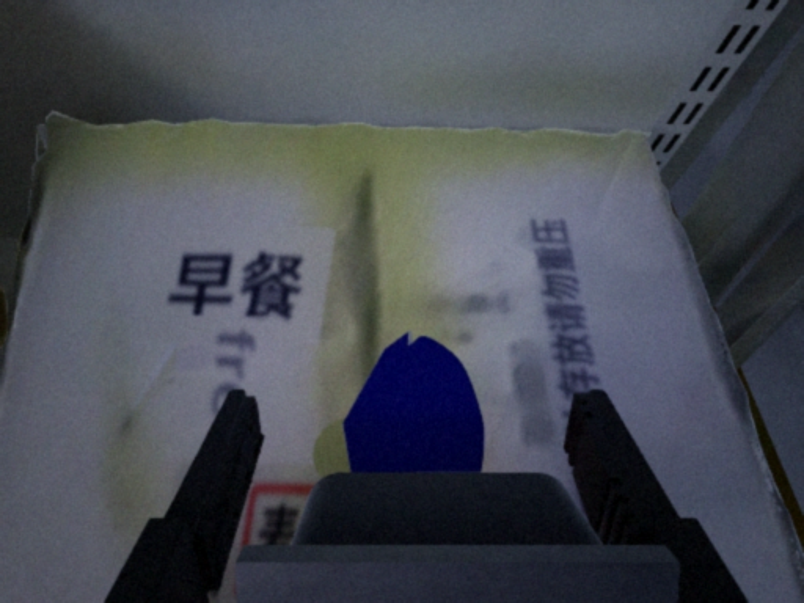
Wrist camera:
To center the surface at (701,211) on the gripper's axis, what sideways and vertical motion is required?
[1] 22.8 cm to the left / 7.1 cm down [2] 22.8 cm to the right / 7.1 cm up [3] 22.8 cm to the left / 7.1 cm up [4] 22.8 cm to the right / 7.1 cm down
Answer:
[4]
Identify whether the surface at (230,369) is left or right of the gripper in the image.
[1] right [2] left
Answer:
[2]
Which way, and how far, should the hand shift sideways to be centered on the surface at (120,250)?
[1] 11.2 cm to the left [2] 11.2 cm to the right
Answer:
[1]
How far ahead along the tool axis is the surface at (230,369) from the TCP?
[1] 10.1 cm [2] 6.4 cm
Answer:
[2]
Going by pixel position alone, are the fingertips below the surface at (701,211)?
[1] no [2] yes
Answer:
[2]
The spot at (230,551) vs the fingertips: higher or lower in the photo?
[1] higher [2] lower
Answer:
[2]
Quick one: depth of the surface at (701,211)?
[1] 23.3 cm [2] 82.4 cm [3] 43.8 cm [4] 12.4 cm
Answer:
[3]
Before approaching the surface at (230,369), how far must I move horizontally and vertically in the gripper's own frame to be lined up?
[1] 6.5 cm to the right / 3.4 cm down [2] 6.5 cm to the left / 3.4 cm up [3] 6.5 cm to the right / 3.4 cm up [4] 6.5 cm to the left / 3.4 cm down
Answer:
[4]
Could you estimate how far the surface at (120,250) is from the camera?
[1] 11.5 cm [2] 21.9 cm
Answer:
[2]
